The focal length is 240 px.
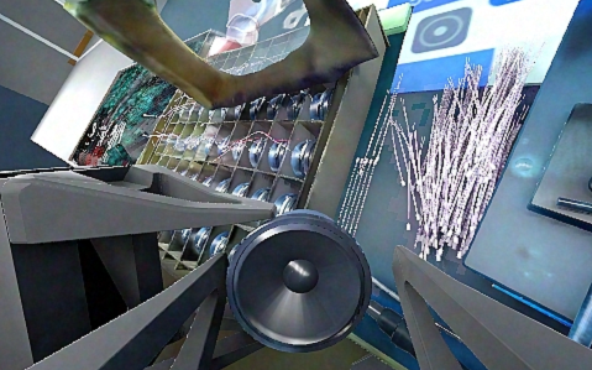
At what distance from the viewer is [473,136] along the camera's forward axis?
20.3 centimetres

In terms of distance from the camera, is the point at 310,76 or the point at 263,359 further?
the point at 263,359

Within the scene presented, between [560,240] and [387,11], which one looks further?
[387,11]

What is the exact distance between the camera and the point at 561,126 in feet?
0.41

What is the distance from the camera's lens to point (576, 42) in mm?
131

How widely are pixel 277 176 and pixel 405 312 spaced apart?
0.682 ft

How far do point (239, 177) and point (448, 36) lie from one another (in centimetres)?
32.2

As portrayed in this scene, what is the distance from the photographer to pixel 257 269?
0.10 meters

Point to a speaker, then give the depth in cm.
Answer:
(319, 286), 10.5 cm

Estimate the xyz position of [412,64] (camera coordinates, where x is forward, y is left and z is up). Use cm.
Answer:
(28.7, -15.2, 15.3)

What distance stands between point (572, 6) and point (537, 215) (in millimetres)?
237

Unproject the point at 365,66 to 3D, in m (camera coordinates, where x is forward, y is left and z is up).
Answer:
(0.281, -0.088, 0.145)

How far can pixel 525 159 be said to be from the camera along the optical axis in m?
0.13

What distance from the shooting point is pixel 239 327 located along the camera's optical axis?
12.4 cm

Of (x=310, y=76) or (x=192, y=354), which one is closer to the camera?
(x=192, y=354)

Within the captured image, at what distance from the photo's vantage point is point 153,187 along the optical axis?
123 mm

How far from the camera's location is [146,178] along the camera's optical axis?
12.3 centimetres

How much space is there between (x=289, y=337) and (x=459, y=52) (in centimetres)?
32.7
